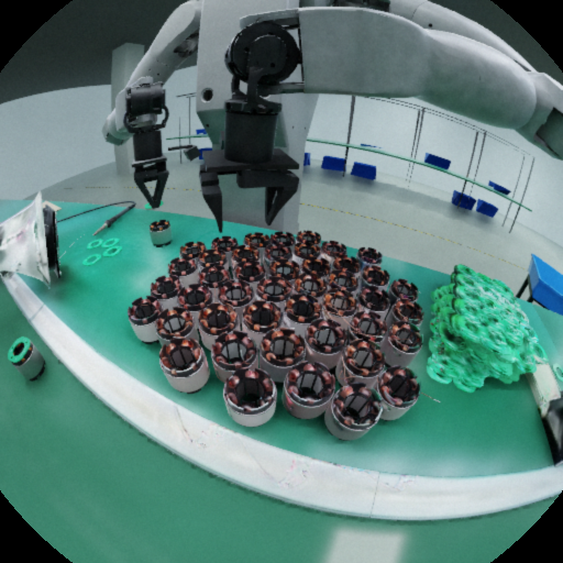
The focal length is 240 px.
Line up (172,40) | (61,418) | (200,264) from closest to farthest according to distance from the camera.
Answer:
1. (61,418)
2. (200,264)
3. (172,40)

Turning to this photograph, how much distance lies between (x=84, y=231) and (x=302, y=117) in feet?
2.05

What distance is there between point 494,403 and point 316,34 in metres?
0.43

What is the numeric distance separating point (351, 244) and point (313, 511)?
86.82 inches

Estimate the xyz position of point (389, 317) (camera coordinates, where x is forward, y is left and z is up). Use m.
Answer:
(0.276, -0.134, -0.044)

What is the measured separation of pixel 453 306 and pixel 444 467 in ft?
0.67

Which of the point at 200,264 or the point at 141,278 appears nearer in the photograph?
the point at 200,264

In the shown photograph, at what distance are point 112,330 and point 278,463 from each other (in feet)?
0.82

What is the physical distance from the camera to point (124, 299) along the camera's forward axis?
0.30 metres

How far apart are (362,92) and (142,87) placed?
1.257 ft

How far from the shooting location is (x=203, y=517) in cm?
12.2

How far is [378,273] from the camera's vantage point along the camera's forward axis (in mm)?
334

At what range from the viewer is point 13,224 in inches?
8.00

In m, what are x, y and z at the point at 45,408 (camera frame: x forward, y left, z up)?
(0.156, 0.277, -0.149)

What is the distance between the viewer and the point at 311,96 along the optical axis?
482 millimetres

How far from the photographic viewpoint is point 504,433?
0.15 meters

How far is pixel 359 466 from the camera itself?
0.16 meters

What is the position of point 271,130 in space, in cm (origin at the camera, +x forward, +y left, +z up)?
(21.6, 1.1, 15.6)

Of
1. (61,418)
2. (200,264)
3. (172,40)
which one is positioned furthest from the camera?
(172,40)

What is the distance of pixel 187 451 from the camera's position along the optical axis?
15.9 cm

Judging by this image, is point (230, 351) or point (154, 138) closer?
point (230, 351)

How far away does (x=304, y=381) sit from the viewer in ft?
0.68

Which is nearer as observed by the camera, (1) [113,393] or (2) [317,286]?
(1) [113,393]
